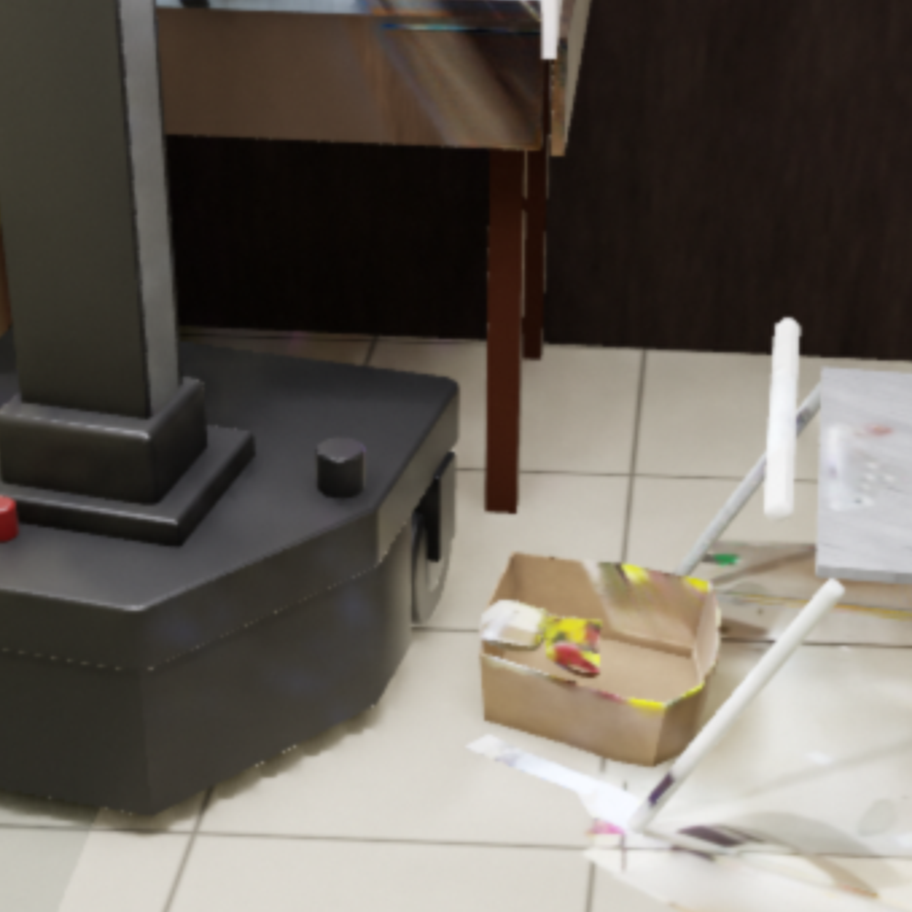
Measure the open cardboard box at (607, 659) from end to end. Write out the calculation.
Actual span ≈ 26.3 cm
Edge pixels: (479, 633), (712, 681)
Apparent span = √((712 − 479)² + (681 − 633)²) = 238 px
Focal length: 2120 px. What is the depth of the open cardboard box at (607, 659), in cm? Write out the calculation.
Distance = focal length × actual span ÷ apparent span = 2120 × 26.3 ÷ 238 = 234.3 cm
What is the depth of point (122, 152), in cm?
202.3
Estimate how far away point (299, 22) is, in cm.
235.9
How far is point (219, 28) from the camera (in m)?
2.370
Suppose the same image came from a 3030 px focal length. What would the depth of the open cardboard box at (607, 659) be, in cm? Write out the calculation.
Distance = focal length × actual span ÷ apparent span = 3030 × 26.3 ÷ 238 = 334.8 cm
